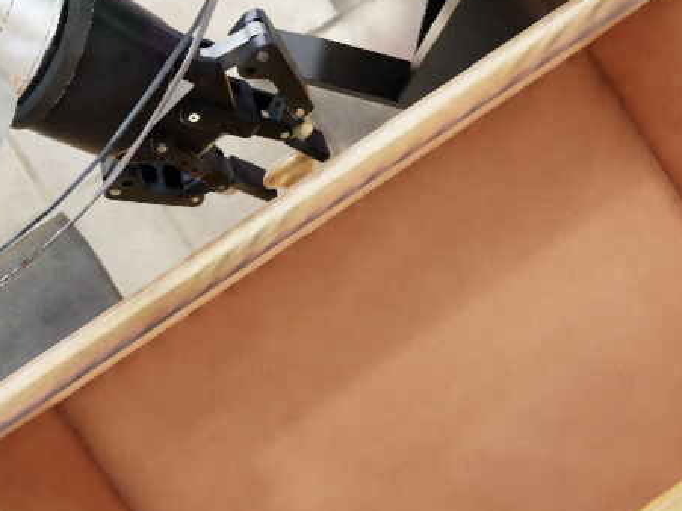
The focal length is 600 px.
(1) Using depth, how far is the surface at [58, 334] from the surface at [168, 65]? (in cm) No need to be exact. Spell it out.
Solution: Ninety-four centimetres.
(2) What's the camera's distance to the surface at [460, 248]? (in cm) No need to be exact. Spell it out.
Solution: Forty-six centimetres.
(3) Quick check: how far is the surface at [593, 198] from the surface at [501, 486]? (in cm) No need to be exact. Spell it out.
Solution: Twenty-three centimetres.
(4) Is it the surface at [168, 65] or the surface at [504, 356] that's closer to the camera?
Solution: The surface at [168, 65].
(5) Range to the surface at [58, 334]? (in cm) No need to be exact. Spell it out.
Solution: One hundred six centimetres.
